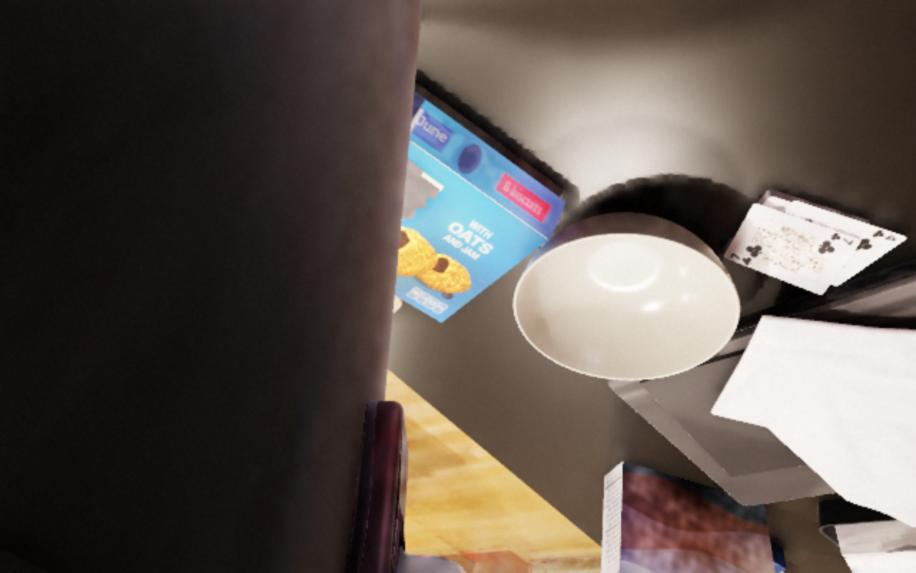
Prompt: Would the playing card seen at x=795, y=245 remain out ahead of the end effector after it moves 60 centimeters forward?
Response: No.

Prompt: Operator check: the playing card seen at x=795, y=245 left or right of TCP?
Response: From what I can see, right.

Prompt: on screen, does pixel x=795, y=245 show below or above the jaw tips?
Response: In the frame, pixel x=795, y=245 is above the jaw tips.

